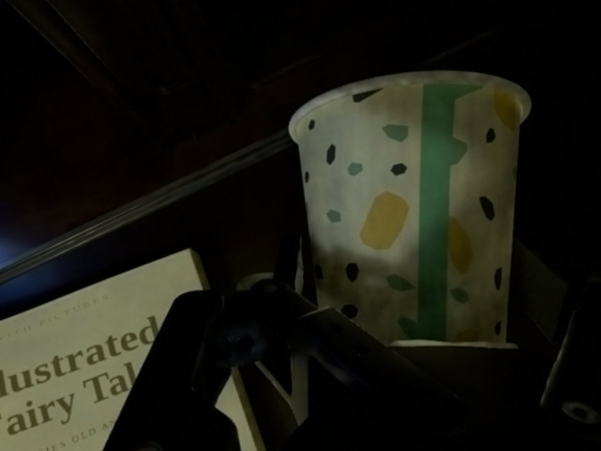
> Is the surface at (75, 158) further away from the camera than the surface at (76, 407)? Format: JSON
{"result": true}
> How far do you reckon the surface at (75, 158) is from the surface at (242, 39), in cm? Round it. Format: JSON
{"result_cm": 11}
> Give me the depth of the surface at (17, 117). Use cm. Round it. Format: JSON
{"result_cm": 21}
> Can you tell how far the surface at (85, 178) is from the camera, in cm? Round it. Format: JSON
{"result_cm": 20}
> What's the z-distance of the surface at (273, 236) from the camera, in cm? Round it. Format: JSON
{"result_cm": 20}
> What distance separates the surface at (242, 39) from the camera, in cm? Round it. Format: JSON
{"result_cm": 21}
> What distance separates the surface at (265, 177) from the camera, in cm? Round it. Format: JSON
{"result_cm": 20}
